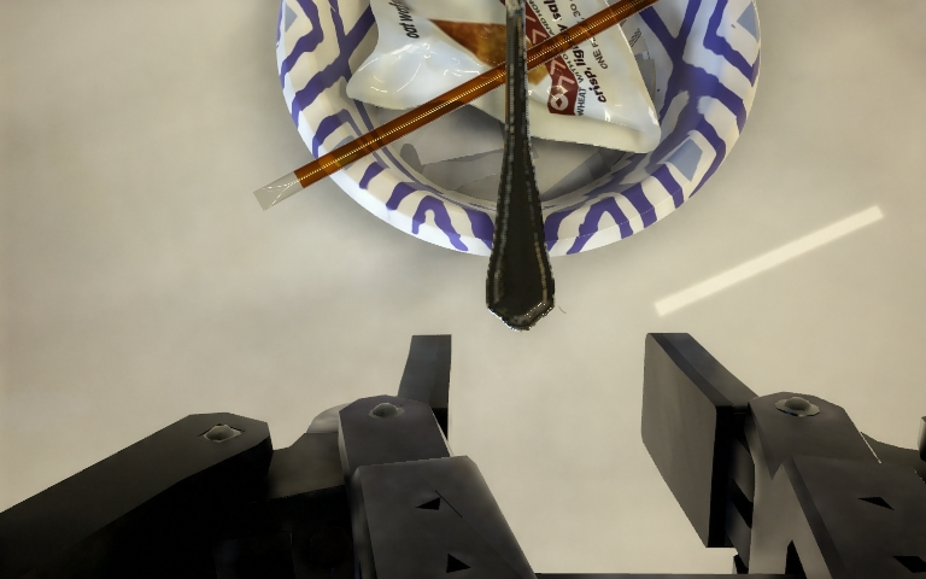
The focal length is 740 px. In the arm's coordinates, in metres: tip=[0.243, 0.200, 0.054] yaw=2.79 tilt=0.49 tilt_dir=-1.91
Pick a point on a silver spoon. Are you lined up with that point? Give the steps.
Silver spoon: at (520, 278)
Spot straight below the gripper: (515, 423)
Gap right in the image ≈ 0.000 m
Gap up in the image ≈ 0.035 m
Image right, in the arm's axes = (cos(yaw), sin(yaw)) = (cos(2.79), sin(2.79)) = (-0.939, 0.344)
Image up, in the arm's axes = (-sin(yaw), cos(yaw)) = (-0.344, -0.939)
Move = gap right · image right + gap up · image up = 0.000 · (-0.939, 0.344) + 0.035 · (-0.344, -0.939) = (-0.012, -0.033) m
Goal = tip + move = (0.243, 0.200) + (-0.012, -0.033) = (0.231, 0.167) m
Length of the move = √((-0.012)² + (-0.033)²) = 0.035 m
Lined up (within 0.02 m)? 0.035 ≥ 0.02, so no
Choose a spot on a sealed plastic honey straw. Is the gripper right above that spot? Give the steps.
Sealed plastic honey straw: at (441, 104)
Spot straight below the gripper: (515, 423)
Gap right in the image ≈ -0.022 m
Gap up in the image ≈ 0.090 m
Image right, in the arm's axes = (cos(yaw), sin(yaw)) = (cos(2.79), sin(2.79)) = (-0.939, 0.344)
Image up, in the arm's axes = (-sin(yaw), cos(yaw)) = (-0.344, -0.939)
Move = gap right · image right + gap up · image up = -0.022 · (-0.939, 0.344) + 0.090 · (-0.344, -0.939) = (-0.010, -0.092) m
Goal = tip + move = (0.243, 0.200) + (-0.010, -0.092) = (0.233, 0.108) m
Length of the move = √((-0.010)² + (-0.092)²) = 0.093 m
Lined up (within 0.02 m)? 0.093 ≥ 0.02, so no
